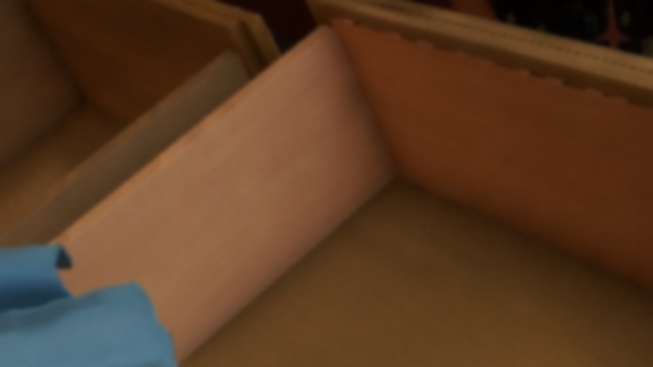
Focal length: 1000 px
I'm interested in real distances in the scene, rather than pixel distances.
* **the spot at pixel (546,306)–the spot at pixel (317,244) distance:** 4.5 inches
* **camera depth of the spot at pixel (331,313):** 16.2 inches
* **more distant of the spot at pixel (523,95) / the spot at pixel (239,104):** the spot at pixel (239,104)
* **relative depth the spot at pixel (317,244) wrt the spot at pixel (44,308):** 8.0 inches
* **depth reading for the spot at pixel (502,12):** 16.0 inches
